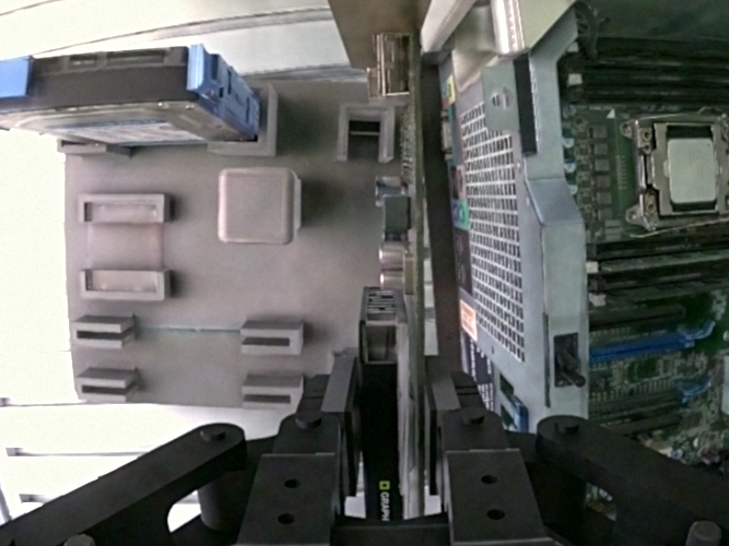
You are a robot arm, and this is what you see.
distance from camera to the silver cpu at <697, 154> (inches) ... 13.1
closest between the green ram stick at <658, 260> and the spot at <273, 523> ... spot at <273, 523>
depth reading for the gpu at <383, 34> (inches) ... 4.7
depth to the hard drive at <89, 110> (inches) ... 7.8
the spot at <665, 16> distance from lens (inches) ... 11.5
farthest of the spot at <378, 505> and the spot at <131, 524> ... spot at <378, 505>
